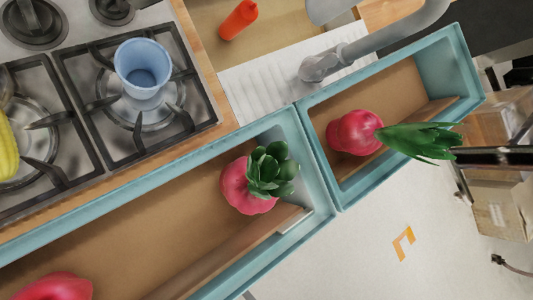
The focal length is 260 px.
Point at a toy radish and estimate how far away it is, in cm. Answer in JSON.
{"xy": [241, 183], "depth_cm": 18.2}
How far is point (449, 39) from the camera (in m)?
0.31
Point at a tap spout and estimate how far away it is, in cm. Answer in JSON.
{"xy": [321, 1], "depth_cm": 25.3}
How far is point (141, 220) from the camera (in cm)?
19.7
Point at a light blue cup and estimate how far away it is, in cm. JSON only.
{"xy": [149, 66], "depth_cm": 28.8}
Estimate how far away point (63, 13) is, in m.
0.28
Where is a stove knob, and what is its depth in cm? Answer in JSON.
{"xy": [41, 19], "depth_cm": 26.0}
